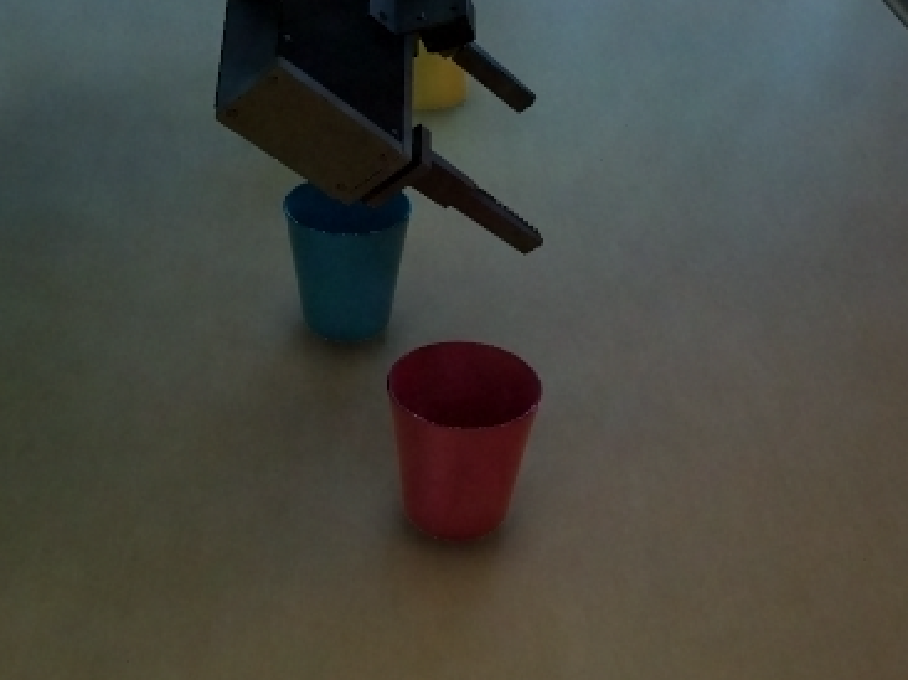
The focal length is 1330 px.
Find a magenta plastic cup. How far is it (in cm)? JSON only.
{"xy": [480, 425], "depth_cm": 70.8}
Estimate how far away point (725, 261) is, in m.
0.932
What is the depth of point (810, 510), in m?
0.725
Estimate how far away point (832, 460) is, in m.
0.760
